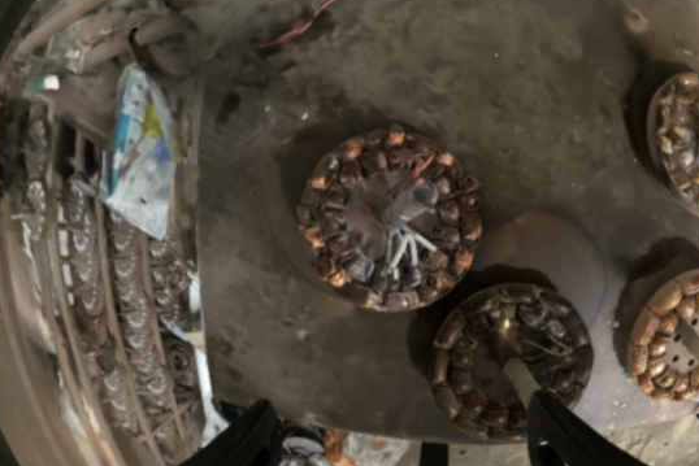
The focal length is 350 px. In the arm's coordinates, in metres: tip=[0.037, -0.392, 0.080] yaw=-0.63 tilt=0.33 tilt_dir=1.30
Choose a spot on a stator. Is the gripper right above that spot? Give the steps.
Stator: pixel (407, 248)
Spot straight below the gripper: (427, 276)
Error right in the image ≈ -0.015 m
Error up in the image ≈ 0.022 m
Image right, in the arm's axes = (cos(yaw), sin(yaw)) = (cos(-0.63), sin(-0.63)) = (0.808, -0.589)
Image up, in the arm's axes = (-sin(yaw), cos(yaw)) = (0.589, 0.808)
Move = error right · image right + error up · image up = -0.015 · (0.808, -0.589) + 0.022 · (0.589, 0.808) = (0.001, 0.027) m
New position = tip + move = (0.037, -0.392) + (0.001, 0.027) = (0.038, -0.365) m
Length of the move = √(0.001² + 0.027²) = 0.027 m
Lined up (within 0.02 m)? 0.027 ≥ 0.02, so no
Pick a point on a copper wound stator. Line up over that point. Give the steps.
Copper wound stator: pixel (698, 303)
Spot straight below the gripper: (427, 276)
Error right in the image ≈ 0.258 m
Error up in the image ≈ -0.042 m
Image right, in the arm's axes = (cos(yaw), sin(yaw)) = (cos(-0.63), sin(-0.63)) = (0.808, -0.589)
Image up, in the arm's axes = (-sin(yaw), cos(yaw)) = (0.589, 0.808)
Move = error right · image right + error up · image up = 0.258 · (0.808, -0.589) + (-0.042) · (0.589, 0.808) = (0.184, -0.186) m
New position = tip + move = (0.037, -0.392) + (0.184, -0.186) = (0.221, -0.578) m
Length of the move = √(0.184² + (-0.186)²) = 0.262 m
Lined up before the move (within 0.02 m)? 0.262 ≥ 0.02, so no
